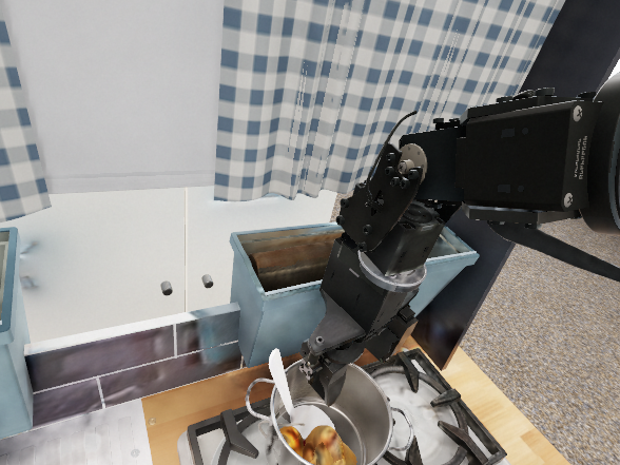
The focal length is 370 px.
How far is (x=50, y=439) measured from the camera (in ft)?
0.969

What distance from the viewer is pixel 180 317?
1.018 feet

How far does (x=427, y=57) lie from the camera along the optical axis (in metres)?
0.260

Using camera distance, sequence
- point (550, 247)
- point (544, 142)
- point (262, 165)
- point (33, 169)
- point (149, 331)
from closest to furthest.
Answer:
1. point (544, 142)
2. point (550, 247)
3. point (33, 169)
4. point (262, 165)
5. point (149, 331)

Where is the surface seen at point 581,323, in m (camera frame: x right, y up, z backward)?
(1.084, -0.367, -1.471)

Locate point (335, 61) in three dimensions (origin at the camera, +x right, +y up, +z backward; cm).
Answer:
(1.6, 10.4, -23.2)

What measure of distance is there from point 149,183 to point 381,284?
15.3cm

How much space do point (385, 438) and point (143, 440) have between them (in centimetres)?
20.9

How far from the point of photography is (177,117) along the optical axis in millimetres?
214

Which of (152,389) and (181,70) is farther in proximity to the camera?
(152,389)

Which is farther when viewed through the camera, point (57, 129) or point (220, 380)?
point (220, 380)

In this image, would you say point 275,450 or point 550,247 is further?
point 275,450

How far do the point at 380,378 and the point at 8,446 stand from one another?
1.139ft

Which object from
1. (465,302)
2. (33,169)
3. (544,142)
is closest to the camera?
(544,142)

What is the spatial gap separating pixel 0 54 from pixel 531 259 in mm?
2071

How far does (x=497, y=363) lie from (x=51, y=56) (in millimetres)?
1361

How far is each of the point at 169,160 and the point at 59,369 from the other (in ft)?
0.631

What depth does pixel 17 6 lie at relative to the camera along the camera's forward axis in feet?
0.521

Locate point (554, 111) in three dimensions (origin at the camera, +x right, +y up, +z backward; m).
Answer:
(0.064, 0.031, -0.099)

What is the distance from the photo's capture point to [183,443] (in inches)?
11.96

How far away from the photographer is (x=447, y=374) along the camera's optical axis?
0.440 meters

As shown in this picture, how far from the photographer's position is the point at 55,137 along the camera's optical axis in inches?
7.52

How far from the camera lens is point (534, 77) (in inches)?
12.72
